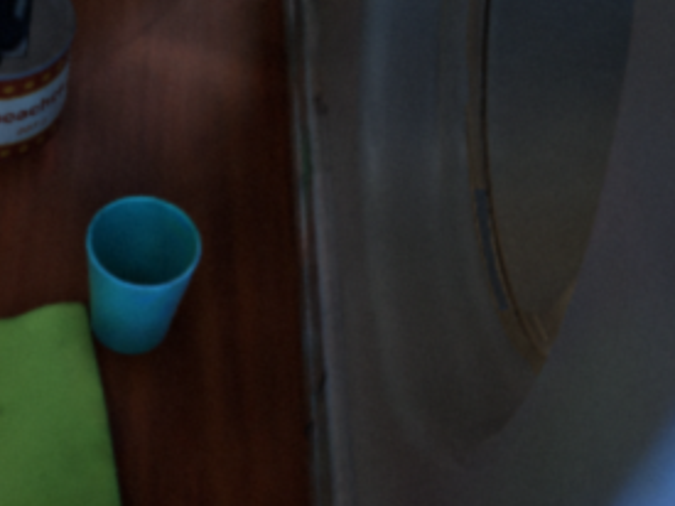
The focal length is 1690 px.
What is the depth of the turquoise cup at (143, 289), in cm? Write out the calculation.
Actual span ≈ 6.1 cm
Edge pixels: (143, 197), (143, 353)
Apparent span = 353 − 197 = 156 px
Depth = focal length × actual span ÷ apparent span = 1690 × 6.1 ÷ 156 = 66.1 cm
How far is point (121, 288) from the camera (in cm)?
60.3
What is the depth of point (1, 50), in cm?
43.4
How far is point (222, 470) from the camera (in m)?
0.619
